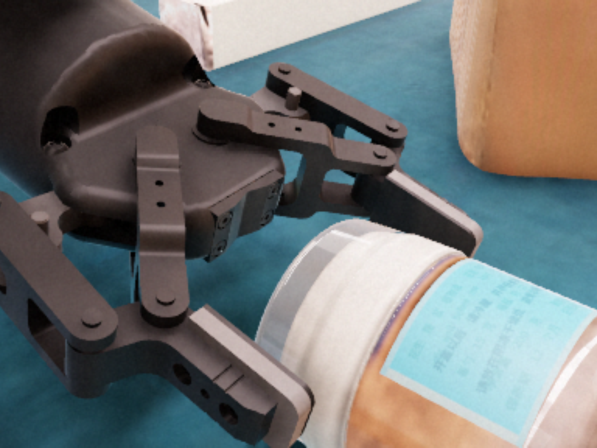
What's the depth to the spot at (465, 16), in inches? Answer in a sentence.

The camera is 17.4 in from the spot at (465, 16).

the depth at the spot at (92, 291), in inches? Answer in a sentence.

I'd estimate 7.4 in.

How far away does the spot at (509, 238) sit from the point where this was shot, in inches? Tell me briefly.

13.1 in or so.

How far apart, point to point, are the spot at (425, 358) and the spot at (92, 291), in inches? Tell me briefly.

About 3.3 in.

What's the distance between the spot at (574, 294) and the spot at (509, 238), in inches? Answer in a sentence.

They're about 1.7 in apart.

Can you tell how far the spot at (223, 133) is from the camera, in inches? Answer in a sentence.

I'd estimate 9.6 in.

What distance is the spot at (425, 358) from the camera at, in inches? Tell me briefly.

Close to 7.0 in.

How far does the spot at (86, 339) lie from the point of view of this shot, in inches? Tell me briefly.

Depth: 7.0 in.

